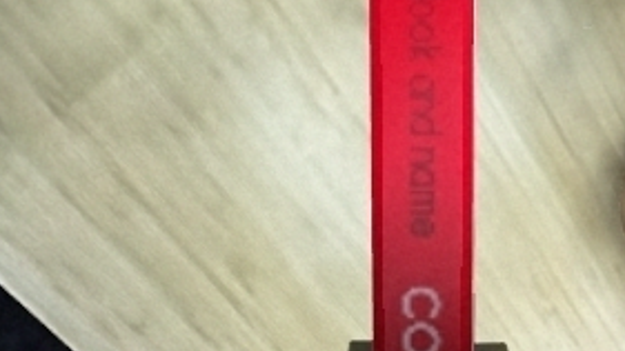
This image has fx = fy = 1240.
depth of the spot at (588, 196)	0.45 m
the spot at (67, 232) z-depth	0.36 m
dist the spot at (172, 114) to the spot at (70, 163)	0.03 m
